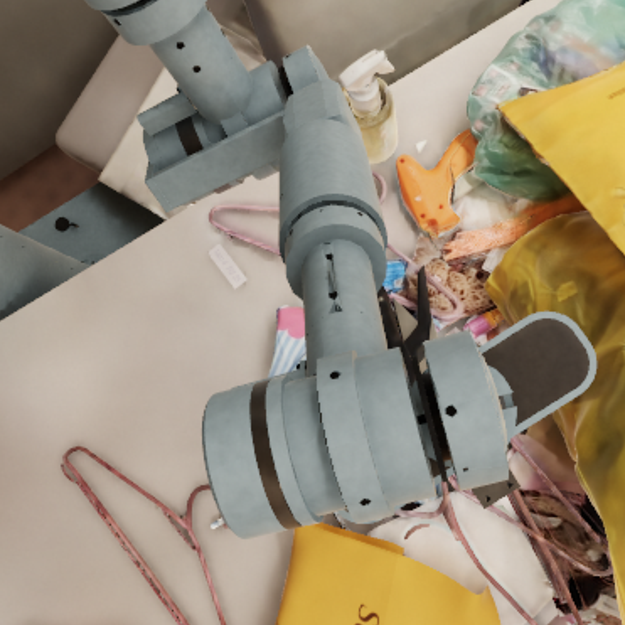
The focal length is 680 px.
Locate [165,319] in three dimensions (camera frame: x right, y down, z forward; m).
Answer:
(-0.170, 0.009, 0.803)

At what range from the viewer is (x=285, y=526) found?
8.56 inches

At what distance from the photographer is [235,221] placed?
811mm

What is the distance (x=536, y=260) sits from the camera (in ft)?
2.149

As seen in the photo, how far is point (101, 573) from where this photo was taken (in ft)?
2.497

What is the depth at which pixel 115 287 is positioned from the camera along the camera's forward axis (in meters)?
0.820

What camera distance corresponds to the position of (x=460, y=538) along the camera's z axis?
25.88 inches

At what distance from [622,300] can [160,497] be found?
526mm

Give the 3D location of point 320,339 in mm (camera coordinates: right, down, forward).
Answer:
(3, 10, 252)

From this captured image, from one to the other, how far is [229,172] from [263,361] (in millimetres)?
326

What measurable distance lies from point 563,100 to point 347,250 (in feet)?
1.587

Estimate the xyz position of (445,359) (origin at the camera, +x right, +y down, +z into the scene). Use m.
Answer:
(0.041, 0.015, 0.207)

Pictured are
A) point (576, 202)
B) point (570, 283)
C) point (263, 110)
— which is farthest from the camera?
point (576, 202)

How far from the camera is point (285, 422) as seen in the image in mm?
212

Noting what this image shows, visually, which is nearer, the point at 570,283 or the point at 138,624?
the point at 570,283

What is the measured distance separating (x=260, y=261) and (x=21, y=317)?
298 millimetres

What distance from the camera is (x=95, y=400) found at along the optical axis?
2.621 ft

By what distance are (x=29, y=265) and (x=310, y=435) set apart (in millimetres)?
794

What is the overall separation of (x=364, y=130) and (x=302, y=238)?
1.399 ft

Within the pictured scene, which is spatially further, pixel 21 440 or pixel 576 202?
pixel 21 440

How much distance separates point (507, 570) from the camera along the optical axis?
644 millimetres

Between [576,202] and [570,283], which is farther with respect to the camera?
[576,202]

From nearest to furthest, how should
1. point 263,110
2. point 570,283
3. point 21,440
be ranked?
point 263,110 < point 570,283 < point 21,440
